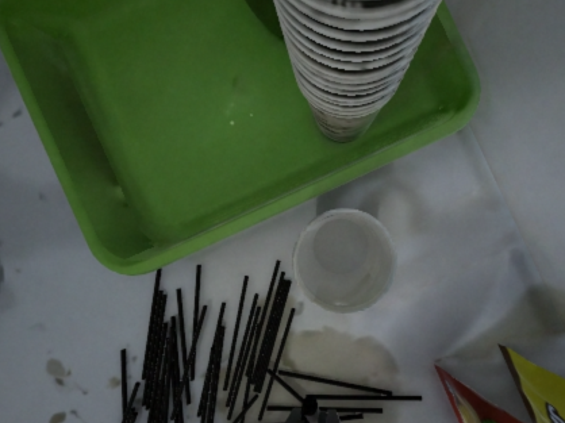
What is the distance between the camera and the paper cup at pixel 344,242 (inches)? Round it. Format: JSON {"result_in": 9}
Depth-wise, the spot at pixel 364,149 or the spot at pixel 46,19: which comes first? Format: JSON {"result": "spot at pixel 364,149"}
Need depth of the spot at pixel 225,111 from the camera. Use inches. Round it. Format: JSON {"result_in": 11}
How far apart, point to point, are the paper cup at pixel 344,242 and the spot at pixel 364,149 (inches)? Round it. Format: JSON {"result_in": 4}
